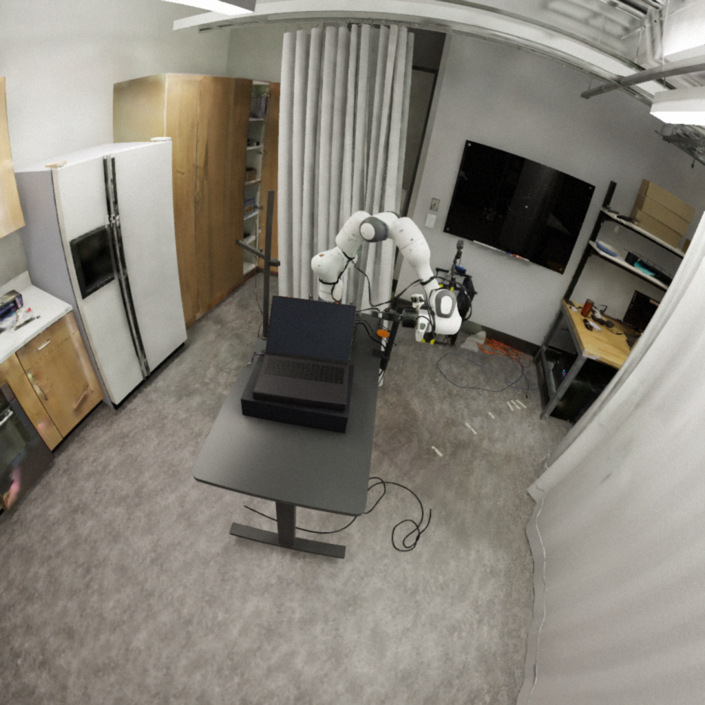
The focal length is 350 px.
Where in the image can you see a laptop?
(297, 328)

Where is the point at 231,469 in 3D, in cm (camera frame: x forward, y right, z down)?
(109.8, -41.0, 39.8)

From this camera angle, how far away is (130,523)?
1565mm

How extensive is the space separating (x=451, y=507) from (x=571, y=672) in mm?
1277

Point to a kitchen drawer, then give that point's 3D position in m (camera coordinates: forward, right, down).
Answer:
(60, 332), at (1.563, -1.718, -0.115)

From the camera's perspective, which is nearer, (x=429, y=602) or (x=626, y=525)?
(x=626, y=525)

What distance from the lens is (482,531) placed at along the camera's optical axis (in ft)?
6.206

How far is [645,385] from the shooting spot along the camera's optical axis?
1.333 metres

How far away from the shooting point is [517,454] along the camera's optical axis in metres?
2.403

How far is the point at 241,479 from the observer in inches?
42.38

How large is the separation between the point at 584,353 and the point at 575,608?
178.1cm

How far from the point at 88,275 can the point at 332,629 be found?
2.267m

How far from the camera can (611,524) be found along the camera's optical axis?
1203 millimetres

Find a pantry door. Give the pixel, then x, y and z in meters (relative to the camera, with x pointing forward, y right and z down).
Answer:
(205,211), at (2.540, -1.200, -1.150)

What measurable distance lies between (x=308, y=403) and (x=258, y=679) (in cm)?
138.8

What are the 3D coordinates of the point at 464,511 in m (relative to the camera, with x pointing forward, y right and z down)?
(1.996, 0.710, 1.011)

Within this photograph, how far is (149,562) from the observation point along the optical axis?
1.432 m

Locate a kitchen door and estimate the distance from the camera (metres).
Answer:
(77,387), 1.798 metres

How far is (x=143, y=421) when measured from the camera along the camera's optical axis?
2.119 meters

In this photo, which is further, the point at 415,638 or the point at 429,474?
the point at 429,474

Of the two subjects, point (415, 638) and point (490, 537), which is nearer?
point (415, 638)
